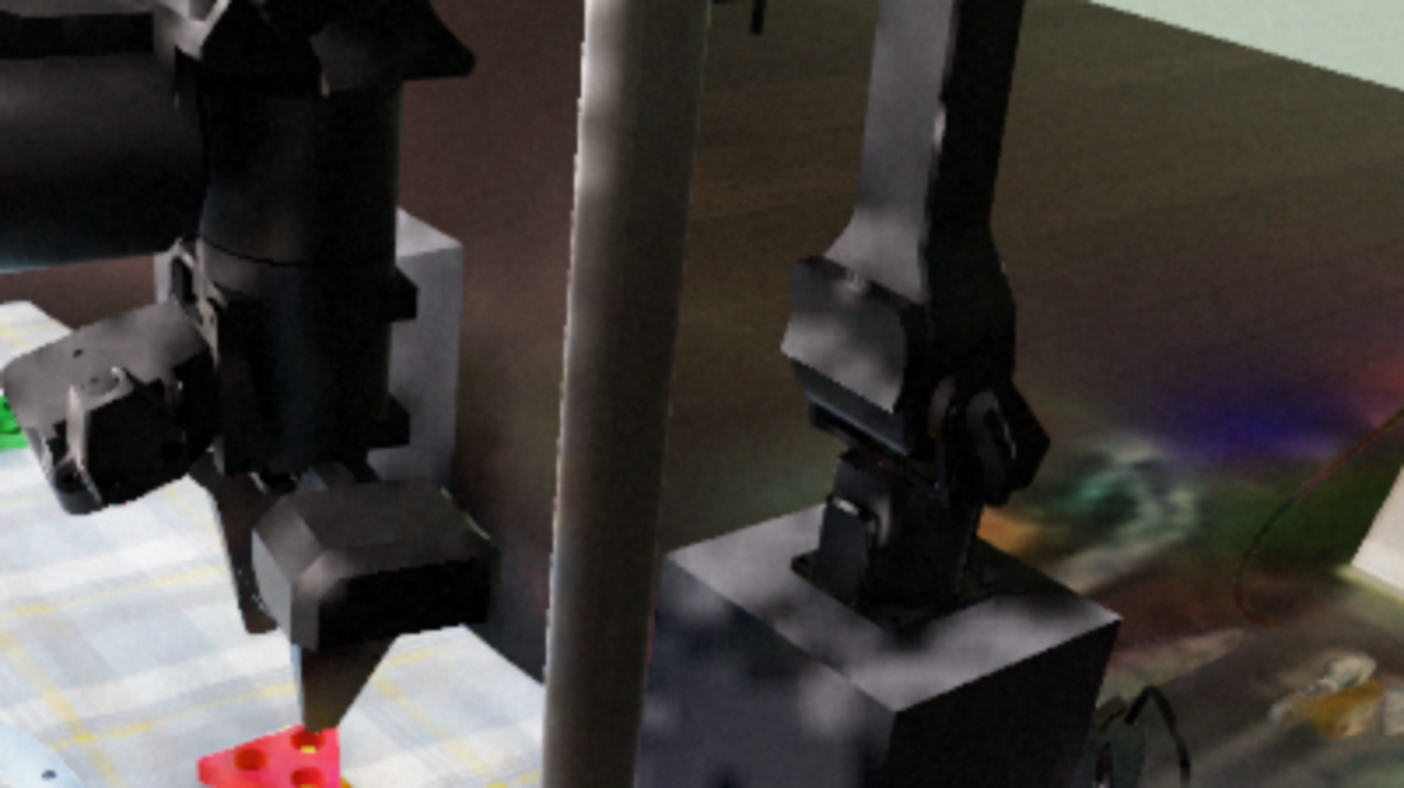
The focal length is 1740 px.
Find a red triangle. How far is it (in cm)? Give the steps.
Location: (295, 747)
Endpoints: (196, 775), (338, 775)
Apparent size = 338 - 196 = 142 px
True size ≈ 4.7 cm
Depth = focal length · true size / apparent size = 1740 · 4.7 / 142 = 57.6 cm
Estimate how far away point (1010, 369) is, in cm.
66.9
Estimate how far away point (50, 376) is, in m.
0.497
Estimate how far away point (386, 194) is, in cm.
48.7
